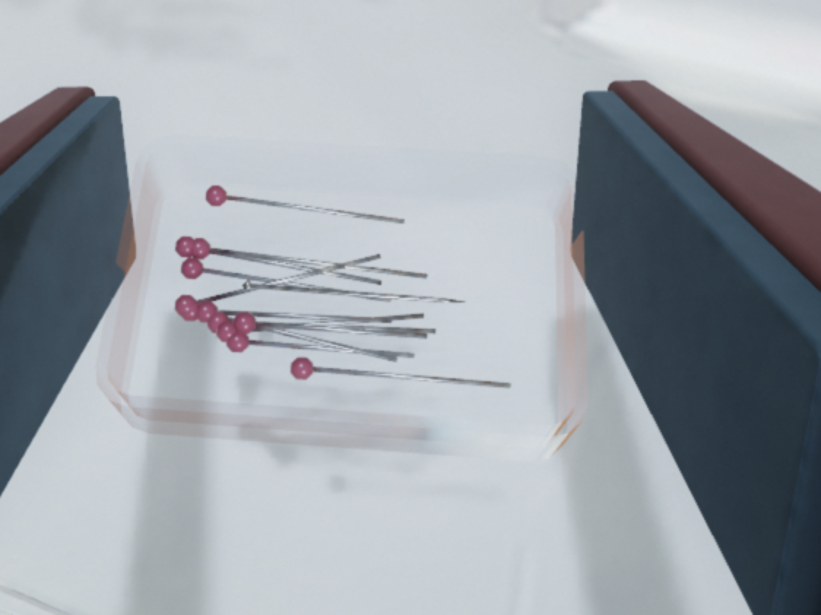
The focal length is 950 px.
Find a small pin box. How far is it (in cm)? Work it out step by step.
Location: (158, 376)
Opposite edges: (114, 278), (585, 312)
Size in the image = √((585 − 114)² + (312 − 278)²) = 472 px
Actual size ≈ 5.1 cm
Distance from the camera = focal length × actual size ÷ size in the image = 950 × 5.1 ÷ 472 = 10.3 cm
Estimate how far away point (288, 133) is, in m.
0.161
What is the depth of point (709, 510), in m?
0.065
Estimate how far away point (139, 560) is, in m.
0.133
